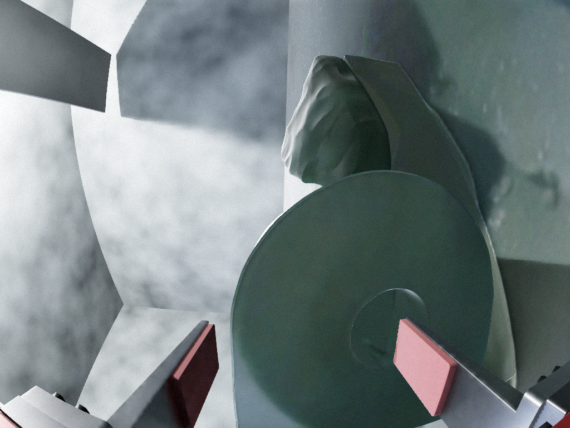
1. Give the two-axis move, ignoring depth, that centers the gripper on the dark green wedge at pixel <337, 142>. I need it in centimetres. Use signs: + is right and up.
[+5.2, +14.2]
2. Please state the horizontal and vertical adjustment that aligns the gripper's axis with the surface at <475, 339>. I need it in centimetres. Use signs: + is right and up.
[+10.6, -1.9]
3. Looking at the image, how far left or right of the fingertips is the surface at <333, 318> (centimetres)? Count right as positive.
+1.1
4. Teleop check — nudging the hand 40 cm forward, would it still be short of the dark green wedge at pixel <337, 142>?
No.
